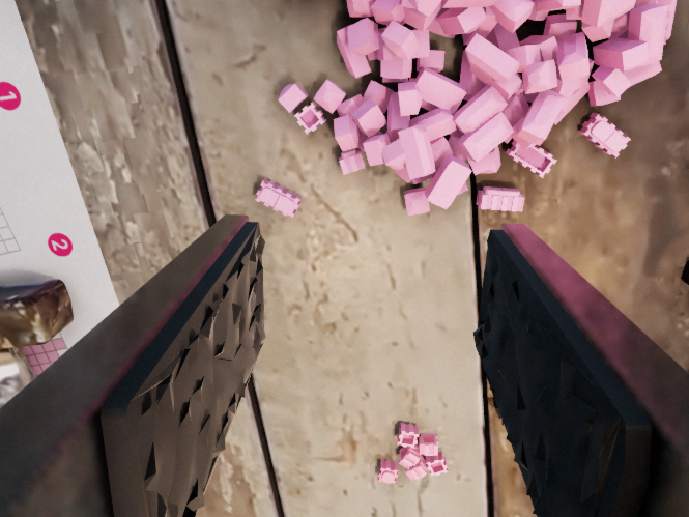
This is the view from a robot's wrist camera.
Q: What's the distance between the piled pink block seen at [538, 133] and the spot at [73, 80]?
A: 15.6 centimetres
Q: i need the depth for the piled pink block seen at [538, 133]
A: 15.9 centimetres
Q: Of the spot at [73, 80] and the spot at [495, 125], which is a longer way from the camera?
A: the spot at [73, 80]
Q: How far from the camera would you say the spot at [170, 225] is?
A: 20.5 centimetres
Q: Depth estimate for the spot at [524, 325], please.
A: 6.5 centimetres
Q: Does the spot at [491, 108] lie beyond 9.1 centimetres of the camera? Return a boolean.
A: true
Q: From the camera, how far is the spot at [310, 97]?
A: 18.6 centimetres
